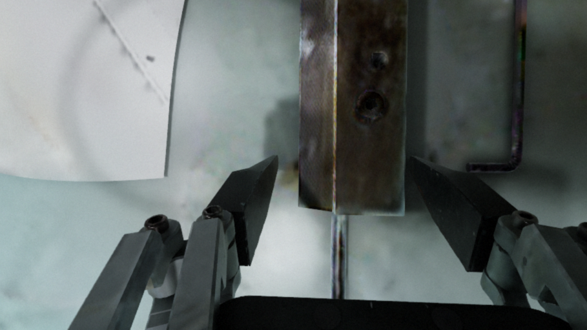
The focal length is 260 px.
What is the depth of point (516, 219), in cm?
6.5
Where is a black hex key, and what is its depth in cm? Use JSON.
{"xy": [518, 133], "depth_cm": 13.7}
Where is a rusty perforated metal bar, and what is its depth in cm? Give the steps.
Pixel: (363, 117)
Endpoints: (299, 127), (406, 128)
Span in the image = sqrt((406 - 299)^2 + (128 - 127)^2) = 107 px
True span ≈ 4.6 cm
Distance = focal length * true span / span in the image = 260 * 4.6 / 107 = 11.2 cm
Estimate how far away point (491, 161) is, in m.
0.14
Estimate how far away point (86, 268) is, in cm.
15.5
